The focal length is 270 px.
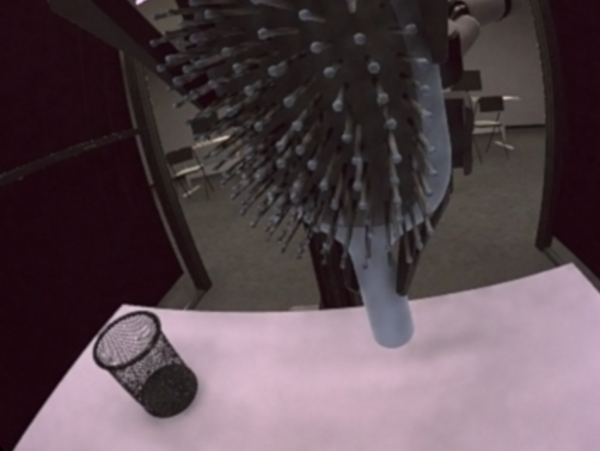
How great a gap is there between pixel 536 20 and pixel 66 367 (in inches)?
102.90

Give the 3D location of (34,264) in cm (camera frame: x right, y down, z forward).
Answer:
(-106.3, 17.7, 71.5)

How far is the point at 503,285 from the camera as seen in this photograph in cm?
29.4

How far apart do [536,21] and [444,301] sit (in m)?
1.440

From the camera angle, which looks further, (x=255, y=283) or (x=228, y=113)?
(x=255, y=283)

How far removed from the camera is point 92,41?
919mm

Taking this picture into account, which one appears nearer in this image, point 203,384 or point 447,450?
point 447,450

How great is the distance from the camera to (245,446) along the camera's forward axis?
0.200 metres

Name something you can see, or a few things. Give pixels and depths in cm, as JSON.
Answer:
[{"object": "light blue hairbrush", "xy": [342, 45], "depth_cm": 5.2}, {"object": "black mesh cup", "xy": [190, 385], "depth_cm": 26.0}]

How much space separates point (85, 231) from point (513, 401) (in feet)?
4.877

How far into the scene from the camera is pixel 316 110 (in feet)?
0.217

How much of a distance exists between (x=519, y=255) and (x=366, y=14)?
1.656 meters

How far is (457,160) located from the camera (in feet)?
0.520

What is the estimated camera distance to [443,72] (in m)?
0.169

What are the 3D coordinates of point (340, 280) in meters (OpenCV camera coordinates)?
(0.113, 0.155, 0.749)

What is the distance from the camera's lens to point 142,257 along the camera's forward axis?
53.26 inches

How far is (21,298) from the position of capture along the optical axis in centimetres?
63.3

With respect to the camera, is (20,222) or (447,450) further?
(20,222)
